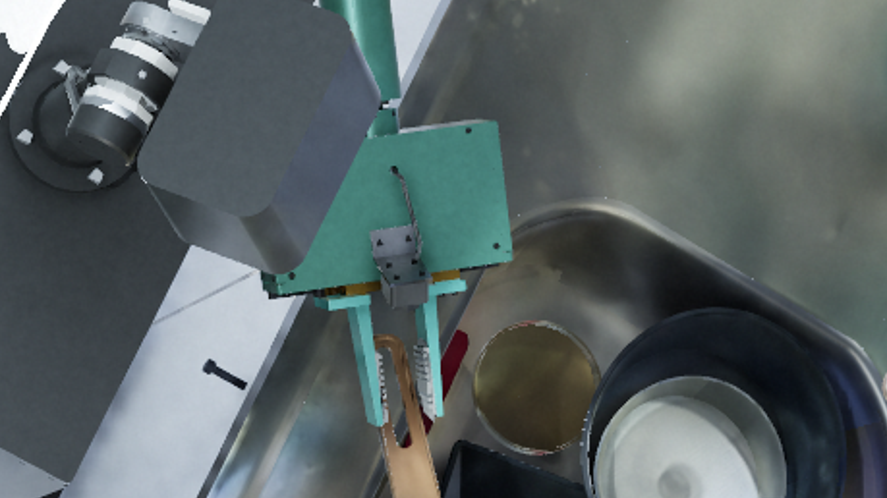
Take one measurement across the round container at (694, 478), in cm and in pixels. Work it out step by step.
Real size ≈ 13.4 cm
Edge pixels: (593, 478), (786, 478)
Size in the image = 786 - 593 = 193 px
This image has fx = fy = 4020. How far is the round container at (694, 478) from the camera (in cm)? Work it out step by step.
Depth = focal length × real size / size in the image = 4020 × 13.4 / 193 = 279.1 cm
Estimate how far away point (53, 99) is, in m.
1.942
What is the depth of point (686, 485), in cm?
274.7
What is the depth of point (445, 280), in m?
2.462
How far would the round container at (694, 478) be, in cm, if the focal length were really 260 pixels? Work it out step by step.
Depth = focal length × real size / size in the image = 260 × 13.4 / 193 = 18.1 cm
